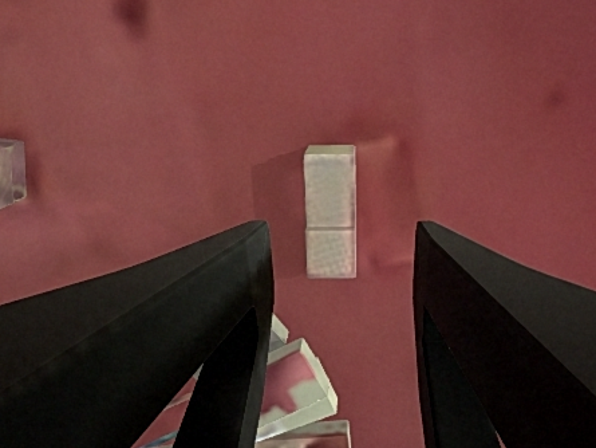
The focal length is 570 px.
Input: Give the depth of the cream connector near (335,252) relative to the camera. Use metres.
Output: Approx. 0.109 metres
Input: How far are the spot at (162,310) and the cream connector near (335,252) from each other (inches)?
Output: Approx. 2.6 inches
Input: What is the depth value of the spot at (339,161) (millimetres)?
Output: Approx. 106 millimetres
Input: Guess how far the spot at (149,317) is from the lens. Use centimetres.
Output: Approx. 4.4 centimetres
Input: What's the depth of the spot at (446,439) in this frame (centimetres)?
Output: Approx. 6.7 centimetres
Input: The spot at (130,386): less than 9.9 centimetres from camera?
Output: Yes
